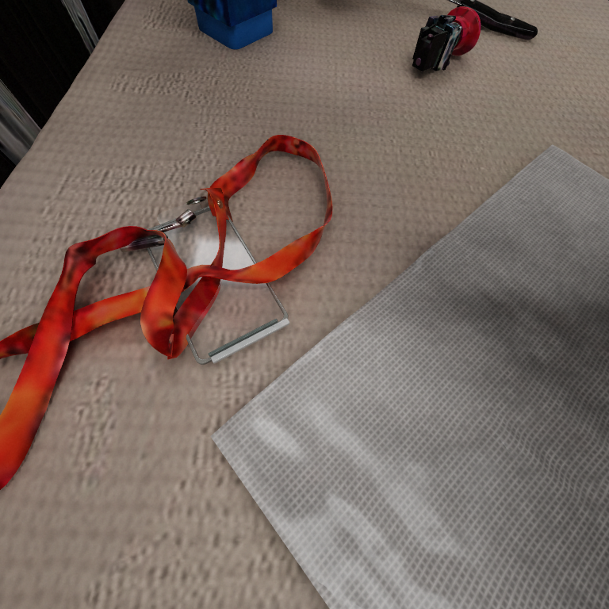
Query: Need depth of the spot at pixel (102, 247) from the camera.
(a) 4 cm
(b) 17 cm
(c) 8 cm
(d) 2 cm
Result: b
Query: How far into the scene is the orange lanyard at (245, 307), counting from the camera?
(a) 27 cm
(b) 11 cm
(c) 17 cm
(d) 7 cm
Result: c
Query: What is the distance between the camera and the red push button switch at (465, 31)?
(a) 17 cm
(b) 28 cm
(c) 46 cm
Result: b
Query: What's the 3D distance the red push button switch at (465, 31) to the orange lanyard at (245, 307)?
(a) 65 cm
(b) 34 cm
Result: b
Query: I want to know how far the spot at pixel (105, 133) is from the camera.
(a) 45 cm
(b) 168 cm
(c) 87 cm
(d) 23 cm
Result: d
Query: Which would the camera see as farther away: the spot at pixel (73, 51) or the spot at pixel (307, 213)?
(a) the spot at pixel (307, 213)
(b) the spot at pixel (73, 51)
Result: b
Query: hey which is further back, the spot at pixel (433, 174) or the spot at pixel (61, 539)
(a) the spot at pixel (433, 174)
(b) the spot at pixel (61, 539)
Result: a
